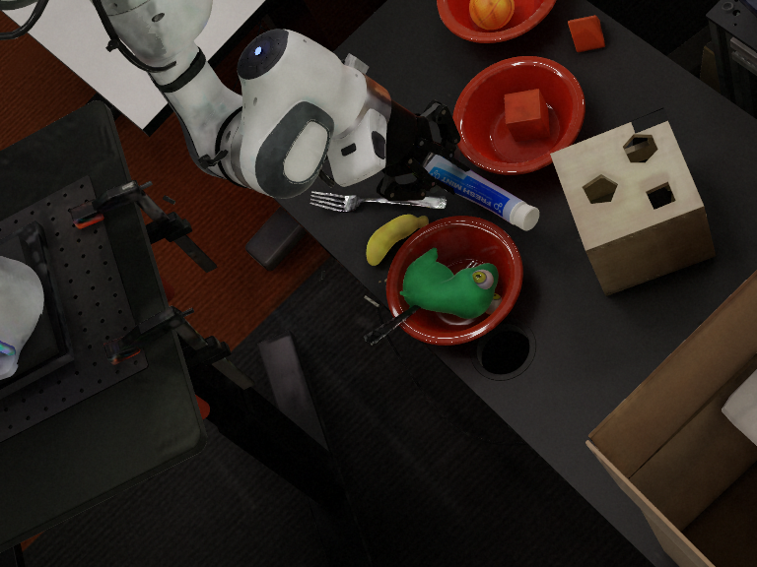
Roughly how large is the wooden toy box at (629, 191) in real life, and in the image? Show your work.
True span ≈ 19.3 cm
Endpoints: (606, 132), (663, 275)
Span in the image = sqrt((663 - 606)^2 + (275 - 132)^2) = 154 px
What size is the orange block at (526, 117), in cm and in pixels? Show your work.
True span ≈ 6.4 cm
Endpoints: (523, 91), (530, 139)
Span in the image = sqrt((530 - 523)^2 + (139 - 91)^2) = 49 px
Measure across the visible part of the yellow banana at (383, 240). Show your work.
True span ≈ 8.3 cm
Endpoints: (366, 255), (415, 216)
Span in the image = sqrt((415 - 366)^2 + (255 - 216)^2) = 63 px
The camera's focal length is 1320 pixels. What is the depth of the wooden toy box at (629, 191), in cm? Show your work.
Distance = focal length * true span / span in the image = 1320 * 19.3 / 154 = 165.4 cm
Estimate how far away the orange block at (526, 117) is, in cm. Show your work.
Distance = focal length * true span / span in the image = 1320 * 6.4 / 49 = 172.4 cm
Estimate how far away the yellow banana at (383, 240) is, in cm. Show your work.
Distance = focal length * true span / span in the image = 1320 * 8.3 / 63 = 173.9 cm
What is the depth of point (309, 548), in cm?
240.1
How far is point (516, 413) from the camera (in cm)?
160.5
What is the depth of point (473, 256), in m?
1.706
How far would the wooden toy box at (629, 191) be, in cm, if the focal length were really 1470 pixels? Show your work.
Distance = focal length * true span / span in the image = 1470 * 19.3 / 154 = 184.2 cm
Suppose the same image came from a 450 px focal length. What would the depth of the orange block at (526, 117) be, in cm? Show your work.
Distance = focal length * true span / span in the image = 450 * 6.4 / 49 = 58.8 cm
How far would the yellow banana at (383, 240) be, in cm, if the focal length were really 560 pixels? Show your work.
Distance = focal length * true span / span in the image = 560 * 8.3 / 63 = 73.8 cm
